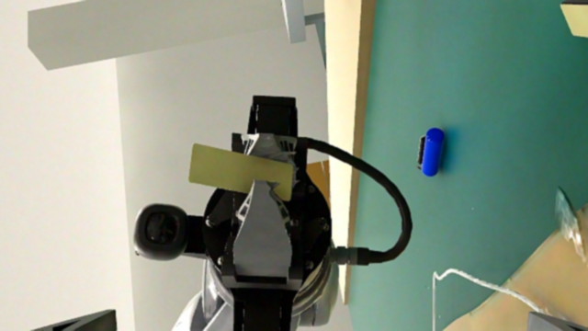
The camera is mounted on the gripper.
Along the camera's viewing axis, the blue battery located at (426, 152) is 0.608 meters out.
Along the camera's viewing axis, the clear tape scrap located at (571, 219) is 0.293 meters out.
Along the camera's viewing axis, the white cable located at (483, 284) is 0.399 meters out.
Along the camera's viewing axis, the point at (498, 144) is 0.450 meters out.
